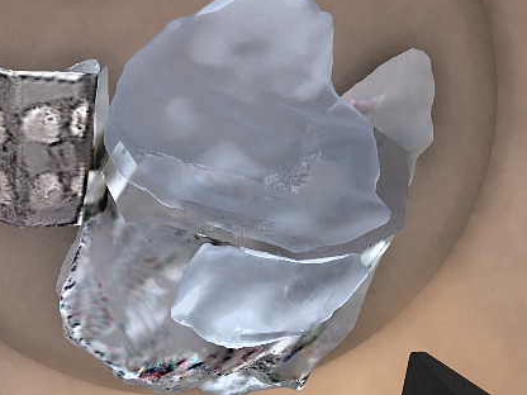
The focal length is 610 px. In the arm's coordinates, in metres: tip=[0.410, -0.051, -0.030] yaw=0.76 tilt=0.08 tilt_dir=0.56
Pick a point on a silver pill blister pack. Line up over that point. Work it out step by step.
Silver pill blister pack: at (27, 167)
Spot straight below the gripper: (192, 277)
Offset right in the picture ~ -0.042 m
Offset up in the picture ~ 0.018 m
Picture right, in the arm's axes = (cos(yaw), sin(yaw)) = (cos(0.76), sin(0.76)) = (0.725, 0.689)
Picture up, in the arm's axes = (-sin(yaw), cos(yaw)) = (-0.689, 0.725)
Move = offset right * picture right + offset up * picture up = -0.042 * (0.725, 0.689) + 0.018 * (-0.689, 0.725) = (-0.043, -0.016) m
Goal = tip + move = (0.410, -0.051) + (-0.043, -0.016) = (0.367, -0.067) m
Distance to move = sqrt((-0.043)**2 + (-0.016)**2) = 0.046 m
Lined up before moving (within 0.02 m)? 0.046 >= 0.02, so no
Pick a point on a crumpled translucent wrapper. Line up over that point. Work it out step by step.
Crumpled translucent wrapper: at (260, 112)
Spot straight below the gripper: (192, 277)
Offset right in the picture ~ 0.020 m
Offset up in the picture ~ 0.031 m
Picture right, in the arm's axes = (cos(yaw), sin(yaw)) = (cos(0.76), sin(0.76)) = (0.725, 0.689)
Picture up, in the arm's axes = (-sin(yaw), cos(yaw)) = (-0.689, 0.725)
Move = offset right * picture right + offset up * picture up = 0.020 * (0.725, 0.689) + 0.031 * (-0.689, 0.725) = (-0.007, 0.036) m
Goal = tip + move = (0.410, -0.051) + (-0.007, 0.036) = (0.403, -0.015) m
Distance to move = sqrt((-0.007)**2 + 0.036**2) = 0.037 m
Lined up before moving (within 0.02 m)? 0.037 >= 0.02, so no
